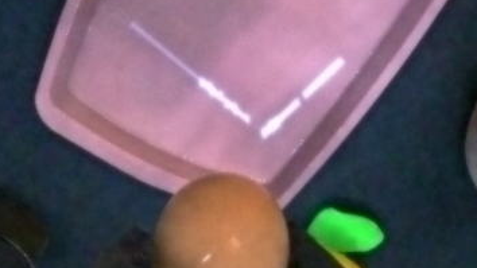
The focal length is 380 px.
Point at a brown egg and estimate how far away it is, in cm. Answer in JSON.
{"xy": [206, 245], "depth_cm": 9.0}
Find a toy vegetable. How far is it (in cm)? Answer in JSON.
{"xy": [330, 225], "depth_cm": 22.8}
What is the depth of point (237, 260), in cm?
8.9
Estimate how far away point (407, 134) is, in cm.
19.7
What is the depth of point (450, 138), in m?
0.197
